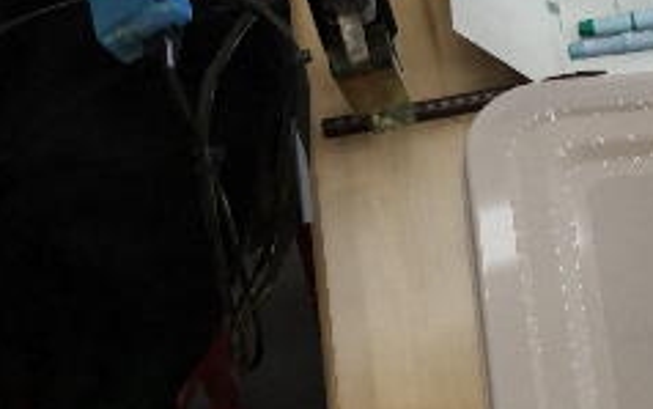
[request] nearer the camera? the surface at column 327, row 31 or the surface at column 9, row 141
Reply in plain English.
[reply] It looks like the surface at column 327, row 31 is nearer.
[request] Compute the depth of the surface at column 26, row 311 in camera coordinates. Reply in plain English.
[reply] Looks like 1.64 m.
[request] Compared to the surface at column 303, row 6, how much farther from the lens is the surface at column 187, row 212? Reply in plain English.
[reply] 0.26 m.
